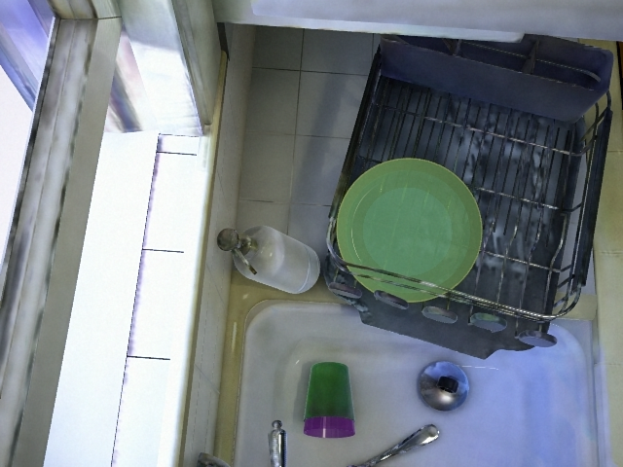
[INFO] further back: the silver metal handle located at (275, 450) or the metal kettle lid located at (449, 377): metal kettle lid
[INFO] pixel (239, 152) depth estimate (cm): 104.6
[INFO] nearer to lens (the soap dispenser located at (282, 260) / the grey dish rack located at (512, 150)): soap dispenser
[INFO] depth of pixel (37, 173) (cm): 49.3
